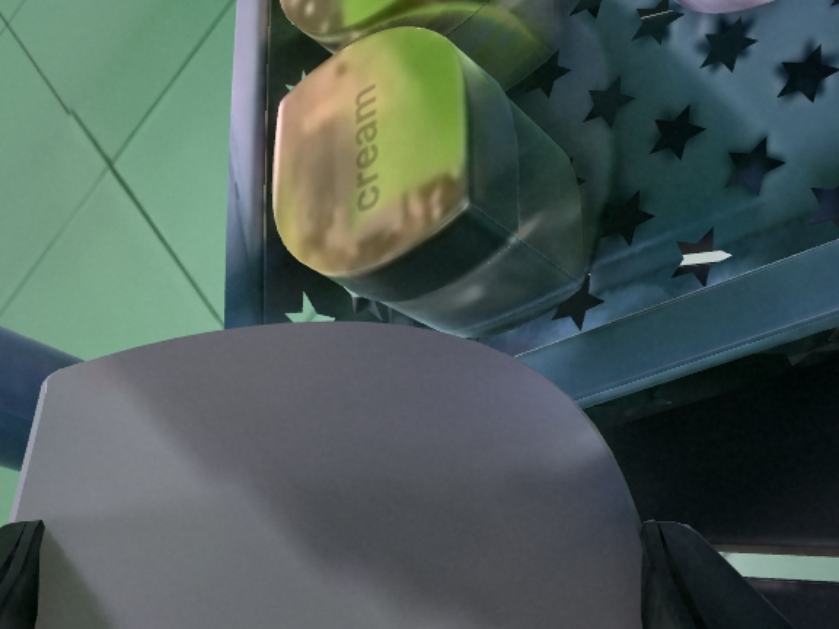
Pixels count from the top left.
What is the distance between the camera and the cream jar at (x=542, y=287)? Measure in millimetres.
231
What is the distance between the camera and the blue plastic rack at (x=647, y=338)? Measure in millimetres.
175
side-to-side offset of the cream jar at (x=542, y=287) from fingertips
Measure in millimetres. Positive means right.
+35
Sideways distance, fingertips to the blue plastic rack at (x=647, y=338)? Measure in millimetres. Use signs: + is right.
+41
